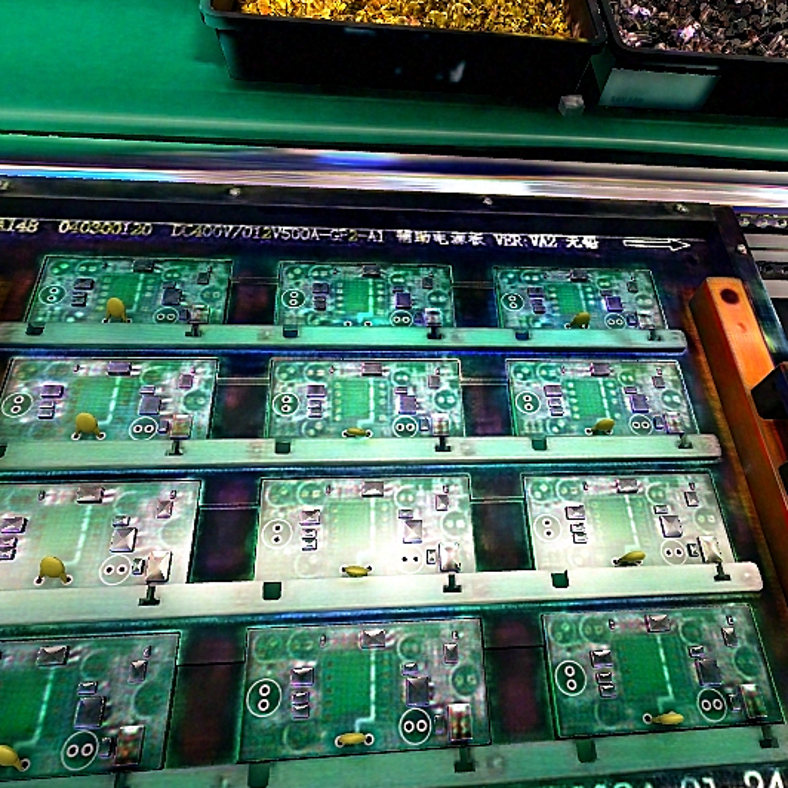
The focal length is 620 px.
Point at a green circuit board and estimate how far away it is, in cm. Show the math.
Position in the image: (428, 658)
Opposite edges: (243, 695), (484, 678)
Size in the image = √((484 − 243)² + (695 − 678)²) = 242 px
True size ≈ 6.6 cm
Distance = focal length × true size / size in the image = 620 × 6.6 / 242 = 16.9 cm
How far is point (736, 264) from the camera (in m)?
0.258
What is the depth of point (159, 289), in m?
0.232
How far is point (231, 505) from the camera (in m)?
0.195
